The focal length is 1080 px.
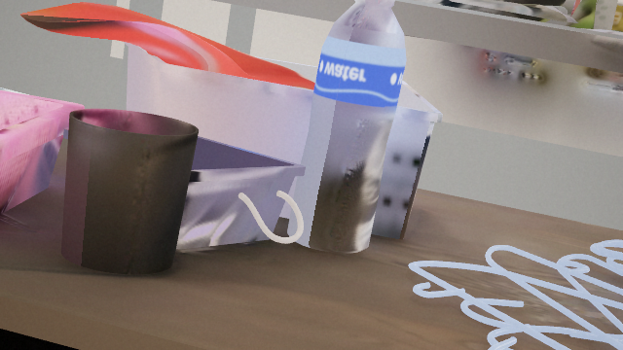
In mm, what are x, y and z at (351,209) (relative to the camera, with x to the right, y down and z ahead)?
(32, 27, 853)

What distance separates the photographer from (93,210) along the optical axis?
714 mm

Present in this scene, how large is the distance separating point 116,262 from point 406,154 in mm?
299

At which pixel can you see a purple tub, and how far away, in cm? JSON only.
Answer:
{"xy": [244, 184], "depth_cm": 82.4}

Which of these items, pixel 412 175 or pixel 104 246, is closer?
pixel 104 246

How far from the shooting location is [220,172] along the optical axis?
2.609 feet

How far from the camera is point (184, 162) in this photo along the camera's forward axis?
728 mm

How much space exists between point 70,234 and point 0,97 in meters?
0.25

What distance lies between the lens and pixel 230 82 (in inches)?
36.37

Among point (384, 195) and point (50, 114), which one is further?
point (384, 195)

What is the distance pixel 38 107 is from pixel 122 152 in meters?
0.25

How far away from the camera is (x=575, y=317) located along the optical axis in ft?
2.46

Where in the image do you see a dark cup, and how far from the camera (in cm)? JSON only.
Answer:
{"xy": [108, 218], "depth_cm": 71.3}

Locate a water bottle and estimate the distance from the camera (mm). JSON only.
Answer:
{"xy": [370, 85], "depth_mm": 833}

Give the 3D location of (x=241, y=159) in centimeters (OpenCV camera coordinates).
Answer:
(-5.7, -1.2, 89.0)

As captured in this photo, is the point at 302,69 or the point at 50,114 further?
the point at 302,69

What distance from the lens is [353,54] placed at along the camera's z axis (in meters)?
0.83

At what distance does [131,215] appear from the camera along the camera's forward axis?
713mm

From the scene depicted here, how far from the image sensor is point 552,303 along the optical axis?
777mm

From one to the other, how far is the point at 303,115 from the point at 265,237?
4.76 inches

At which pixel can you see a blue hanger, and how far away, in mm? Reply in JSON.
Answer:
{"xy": [607, 251], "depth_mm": 877}
